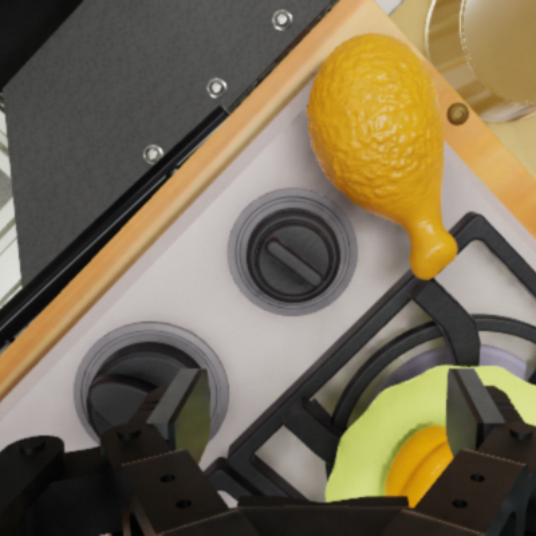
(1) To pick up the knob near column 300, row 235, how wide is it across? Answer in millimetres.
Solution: 52
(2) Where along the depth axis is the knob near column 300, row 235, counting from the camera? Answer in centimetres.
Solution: 24.6
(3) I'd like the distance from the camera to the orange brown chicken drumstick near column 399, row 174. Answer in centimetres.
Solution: 21.9
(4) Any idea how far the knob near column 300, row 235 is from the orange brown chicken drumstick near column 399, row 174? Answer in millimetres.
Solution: 48
